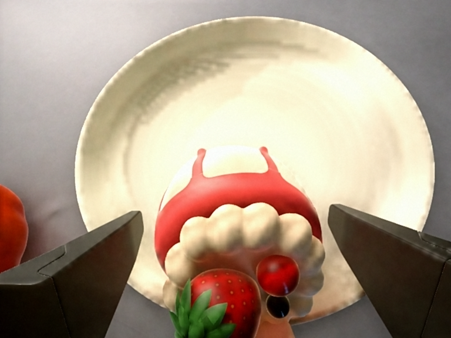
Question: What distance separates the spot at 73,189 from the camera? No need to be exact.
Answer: 16 cm

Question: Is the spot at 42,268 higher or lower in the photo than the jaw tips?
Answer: lower

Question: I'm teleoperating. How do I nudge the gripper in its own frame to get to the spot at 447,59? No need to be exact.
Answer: right: 17 cm, up: 8 cm, forward: 10 cm

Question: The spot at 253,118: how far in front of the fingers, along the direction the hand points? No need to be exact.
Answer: 8 cm

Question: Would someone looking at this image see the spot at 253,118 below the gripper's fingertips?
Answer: no

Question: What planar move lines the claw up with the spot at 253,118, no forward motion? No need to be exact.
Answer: right: 2 cm, up: 3 cm

